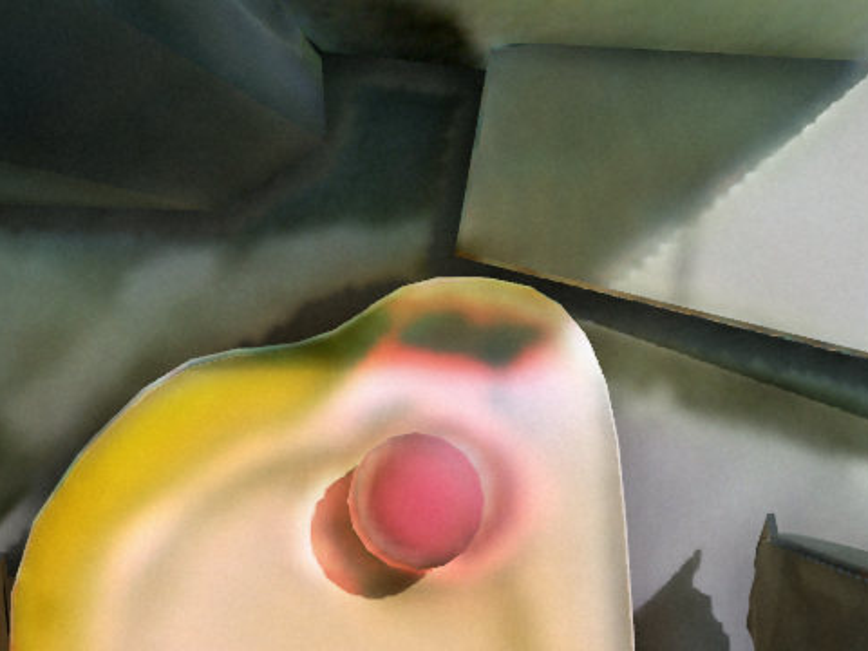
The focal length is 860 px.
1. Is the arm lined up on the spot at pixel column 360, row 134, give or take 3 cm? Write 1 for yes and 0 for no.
0
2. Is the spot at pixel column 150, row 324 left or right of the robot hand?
left
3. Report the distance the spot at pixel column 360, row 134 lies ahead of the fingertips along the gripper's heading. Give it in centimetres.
3.1 cm
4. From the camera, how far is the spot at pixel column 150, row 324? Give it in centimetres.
10.4 cm
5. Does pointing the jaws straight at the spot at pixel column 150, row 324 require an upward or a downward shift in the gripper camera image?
up
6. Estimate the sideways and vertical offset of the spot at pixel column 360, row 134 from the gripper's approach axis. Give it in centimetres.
0.3 cm to the left / 4.6 cm up
